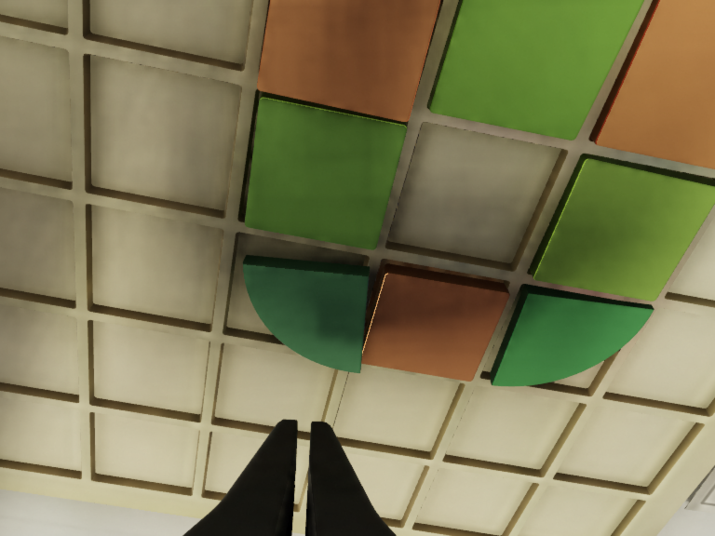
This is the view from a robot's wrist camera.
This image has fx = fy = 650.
| fingertips to the green quarter round tile at pixel (311, 319) | 1 inch |
| fingertips to the green square tile at pixel (637, 221) | 3 inches |
| fingertips to the orange square tile at pixel (695, 112) | 3 inches |
| fingertips to pixel (584, 38) | 3 inches |
| fingertips to pixel (110, 87) | 3 inches |
| fingers to the orange square at pixel (398, 338) forward along the gripper's axis | 1 inch |
